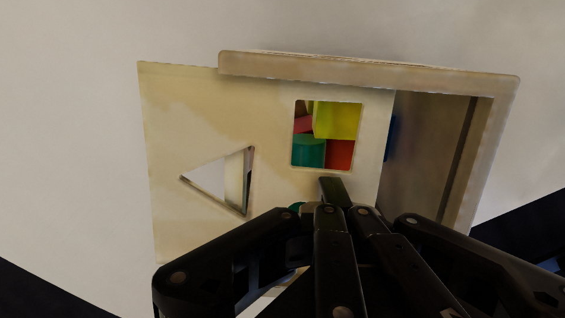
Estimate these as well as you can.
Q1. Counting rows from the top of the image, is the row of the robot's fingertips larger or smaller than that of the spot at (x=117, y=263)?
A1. smaller

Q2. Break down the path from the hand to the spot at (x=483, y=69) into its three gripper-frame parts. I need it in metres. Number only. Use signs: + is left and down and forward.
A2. [-0.155, -0.061, 0.128]

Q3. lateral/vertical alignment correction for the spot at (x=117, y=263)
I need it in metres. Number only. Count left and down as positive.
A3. [0.222, 0.161]

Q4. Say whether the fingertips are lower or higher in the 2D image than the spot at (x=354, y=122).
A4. lower

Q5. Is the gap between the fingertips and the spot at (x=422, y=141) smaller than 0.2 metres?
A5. yes

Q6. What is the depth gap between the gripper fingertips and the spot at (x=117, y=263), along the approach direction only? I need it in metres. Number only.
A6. 0.141

